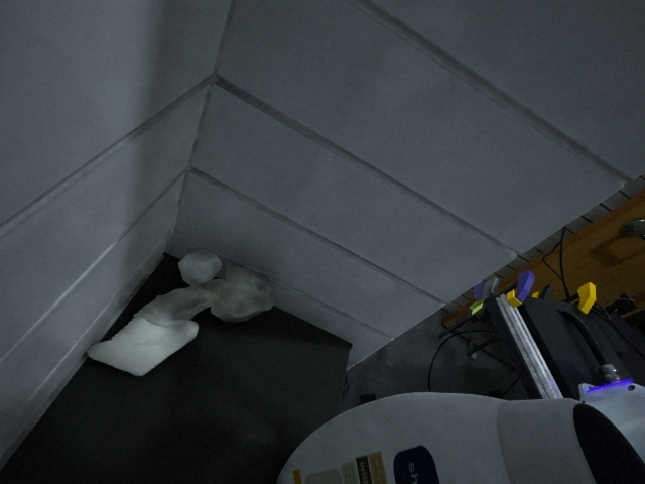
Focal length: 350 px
Question: If I'm looking through this camera, how far away is point column 381, row 32 (cm)? Format: JSON
Answer: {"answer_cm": 17.5}

Question: Compared with point column 178, row 407, is point column 630, row 353 farther from the camera? Format: JSON
Answer: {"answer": true}

Question: the depth at point column 619, row 244 (cm)? Format: JSON
Answer: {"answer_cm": 129.7}

